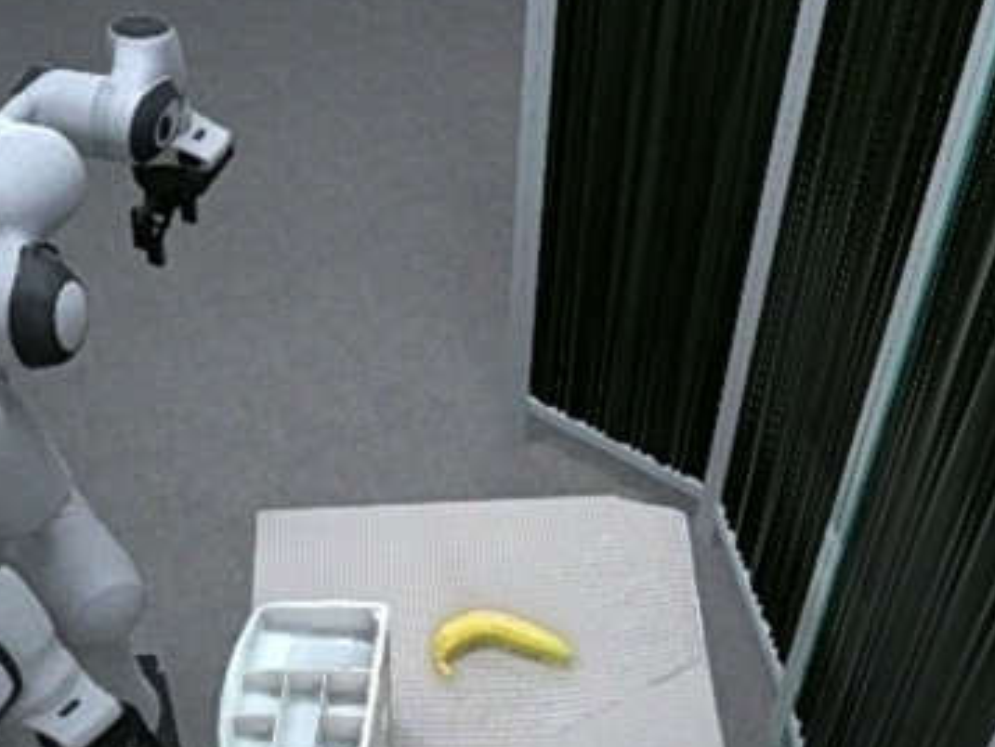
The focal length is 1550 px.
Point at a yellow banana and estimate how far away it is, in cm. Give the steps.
Pixel: (491, 620)
Endpoints: (435, 637), (551, 634)
Span in pixels = sqrt((551 - 435)^2 + (637 - 634)^2) = 116 px
True span: about 15.2 cm
Distance = focal length * true span / span in pixels = 1550 * 15.2 / 116 = 203.1 cm
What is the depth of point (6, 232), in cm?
147.7
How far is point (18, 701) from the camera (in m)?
1.414
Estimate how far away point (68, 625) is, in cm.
160.3
